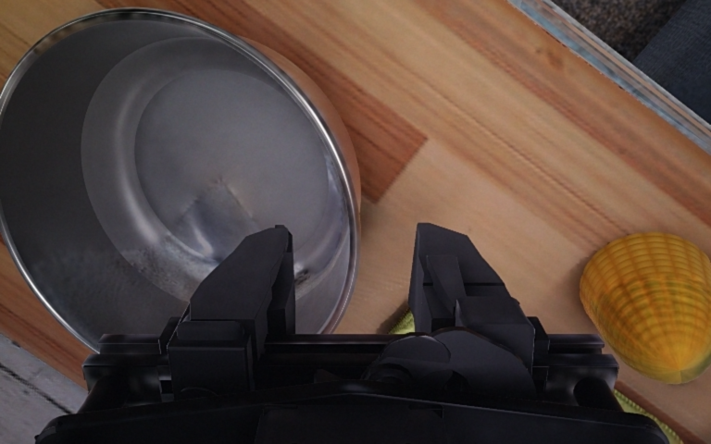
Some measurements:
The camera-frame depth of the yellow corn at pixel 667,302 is 16.0 centimetres.
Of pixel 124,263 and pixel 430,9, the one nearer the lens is pixel 430,9.
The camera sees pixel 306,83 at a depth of 16.6 centimetres.
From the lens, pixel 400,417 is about 8.6 centimetres away.
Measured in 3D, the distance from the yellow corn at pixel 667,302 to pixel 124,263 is 17.9 centimetres.
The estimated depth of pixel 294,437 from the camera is 8.2 centimetres.
